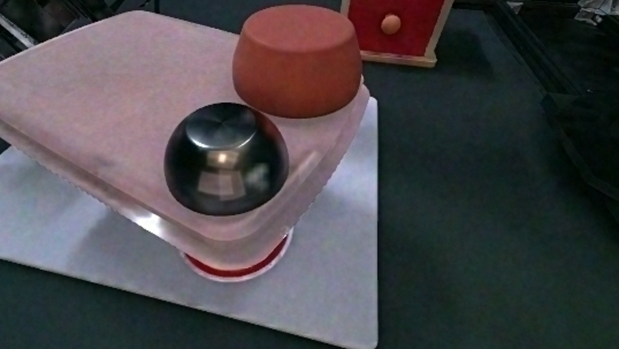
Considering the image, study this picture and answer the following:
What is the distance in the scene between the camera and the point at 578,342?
0.713 feet

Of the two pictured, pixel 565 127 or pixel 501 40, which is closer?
pixel 565 127

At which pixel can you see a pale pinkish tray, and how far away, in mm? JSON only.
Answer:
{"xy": [147, 75], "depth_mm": 160}

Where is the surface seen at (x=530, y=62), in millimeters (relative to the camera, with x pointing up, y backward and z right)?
(161, -463, 307)

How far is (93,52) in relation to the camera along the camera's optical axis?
173 millimetres

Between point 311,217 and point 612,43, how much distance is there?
619mm

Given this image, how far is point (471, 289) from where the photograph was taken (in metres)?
0.231

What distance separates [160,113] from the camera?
0.139 m

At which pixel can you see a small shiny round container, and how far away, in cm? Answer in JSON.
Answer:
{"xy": [231, 144], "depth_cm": 9.7}

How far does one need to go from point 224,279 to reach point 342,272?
8.2 cm

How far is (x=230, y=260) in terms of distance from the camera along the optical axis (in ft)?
0.351

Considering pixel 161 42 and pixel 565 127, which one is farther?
pixel 565 127

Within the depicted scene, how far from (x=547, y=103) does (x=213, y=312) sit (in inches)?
15.89

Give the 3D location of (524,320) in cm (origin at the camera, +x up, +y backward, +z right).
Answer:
(-9.6, -22.2, 13.7)

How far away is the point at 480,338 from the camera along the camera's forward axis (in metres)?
0.211

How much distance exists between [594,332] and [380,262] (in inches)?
5.34

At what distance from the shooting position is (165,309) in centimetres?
19.4

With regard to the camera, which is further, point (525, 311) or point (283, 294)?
point (525, 311)

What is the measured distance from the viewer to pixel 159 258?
208 mm
